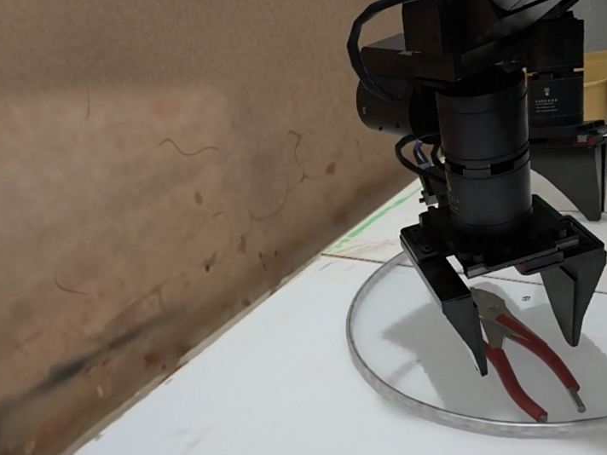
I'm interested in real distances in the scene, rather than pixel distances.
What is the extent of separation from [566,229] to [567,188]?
26.7cm

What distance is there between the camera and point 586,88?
895mm

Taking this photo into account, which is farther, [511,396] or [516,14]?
[511,396]

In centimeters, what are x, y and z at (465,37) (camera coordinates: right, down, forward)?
(9.3, -10.8, 37.3)

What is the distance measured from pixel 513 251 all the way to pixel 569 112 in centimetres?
29.8

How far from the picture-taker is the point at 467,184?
432mm

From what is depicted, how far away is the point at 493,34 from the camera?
0.378 m

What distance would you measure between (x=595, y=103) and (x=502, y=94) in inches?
23.36

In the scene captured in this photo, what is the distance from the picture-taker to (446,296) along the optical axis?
1.440 ft

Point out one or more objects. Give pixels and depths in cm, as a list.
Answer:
- red handled slip joint pliers (486,301): 57.4 cm

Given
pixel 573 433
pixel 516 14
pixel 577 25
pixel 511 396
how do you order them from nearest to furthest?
pixel 516 14 → pixel 573 433 → pixel 511 396 → pixel 577 25

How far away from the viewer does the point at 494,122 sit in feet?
1.326

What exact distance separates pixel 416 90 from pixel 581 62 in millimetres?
312

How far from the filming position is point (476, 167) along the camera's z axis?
16.60 inches

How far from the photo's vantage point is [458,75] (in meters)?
0.383

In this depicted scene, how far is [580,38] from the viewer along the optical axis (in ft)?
2.160

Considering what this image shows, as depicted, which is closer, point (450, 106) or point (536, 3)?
point (536, 3)

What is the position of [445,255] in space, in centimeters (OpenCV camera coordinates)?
(10.6, 2.1, 47.8)
